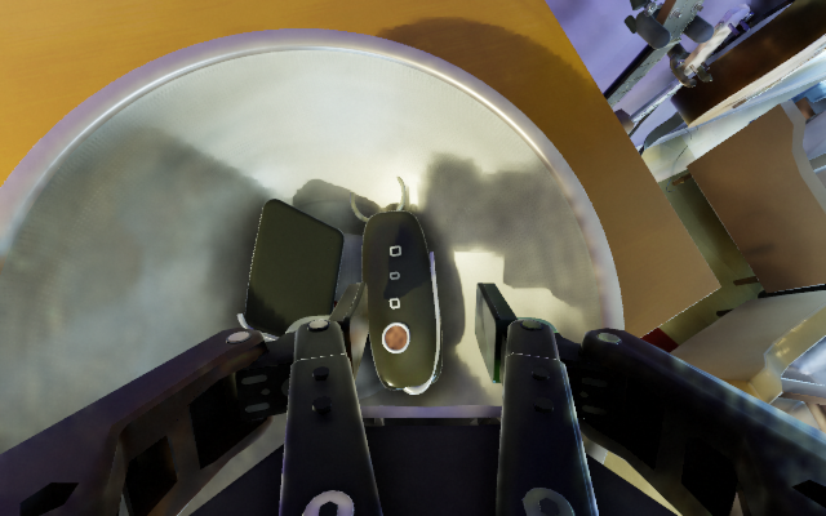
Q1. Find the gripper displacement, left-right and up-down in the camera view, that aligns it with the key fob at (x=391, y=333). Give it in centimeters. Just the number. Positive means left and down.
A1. (1.3, 1.8)

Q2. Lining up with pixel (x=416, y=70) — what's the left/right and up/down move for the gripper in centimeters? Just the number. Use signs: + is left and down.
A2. (0.2, -9.0)

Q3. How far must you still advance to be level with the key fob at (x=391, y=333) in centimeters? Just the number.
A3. 0.9

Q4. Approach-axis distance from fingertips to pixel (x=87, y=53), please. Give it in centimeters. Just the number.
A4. 8.0

